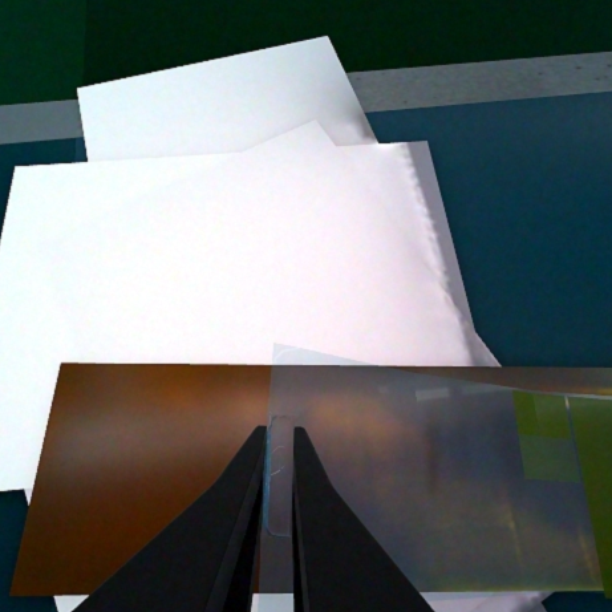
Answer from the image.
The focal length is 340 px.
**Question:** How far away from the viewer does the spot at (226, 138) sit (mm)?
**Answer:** The depth is 264 mm.

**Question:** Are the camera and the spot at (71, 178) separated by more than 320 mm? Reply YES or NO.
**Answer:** NO.

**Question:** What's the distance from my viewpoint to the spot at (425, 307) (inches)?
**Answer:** It's 8.6 in away.

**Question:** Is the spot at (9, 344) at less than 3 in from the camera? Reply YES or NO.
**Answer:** NO.

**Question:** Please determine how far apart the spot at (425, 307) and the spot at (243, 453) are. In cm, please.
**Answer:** Best guess: 16.6 cm.

